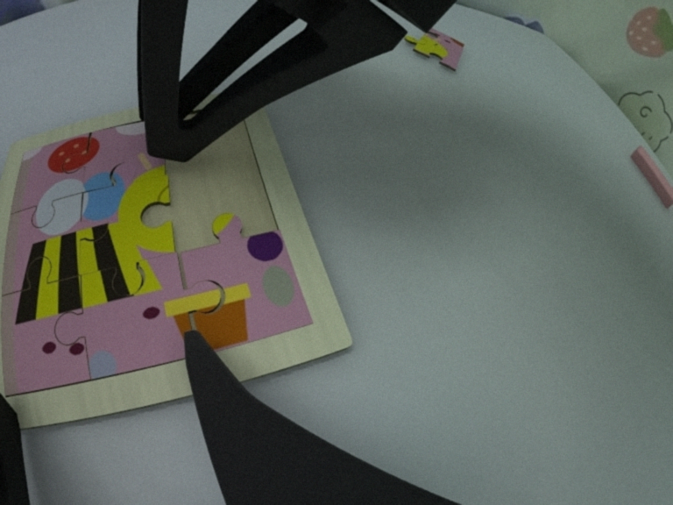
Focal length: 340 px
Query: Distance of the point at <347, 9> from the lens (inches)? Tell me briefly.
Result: Maybe 2.5 inches.
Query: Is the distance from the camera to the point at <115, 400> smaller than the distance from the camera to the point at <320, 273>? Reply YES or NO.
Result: YES
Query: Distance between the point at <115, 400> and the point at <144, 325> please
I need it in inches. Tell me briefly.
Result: 0.8 inches or so.
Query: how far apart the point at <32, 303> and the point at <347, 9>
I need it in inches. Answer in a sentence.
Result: The distance is about 4.3 inches.
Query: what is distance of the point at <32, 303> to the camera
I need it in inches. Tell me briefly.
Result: Roughly 2.7 inches from the viewpoint.
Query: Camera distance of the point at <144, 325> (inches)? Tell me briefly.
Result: Maybe 3.0 inches.
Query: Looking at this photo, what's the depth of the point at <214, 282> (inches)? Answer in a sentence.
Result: I'd estimate 3.5 inches.
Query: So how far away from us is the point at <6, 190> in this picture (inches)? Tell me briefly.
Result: Depth: 3.2 inches.
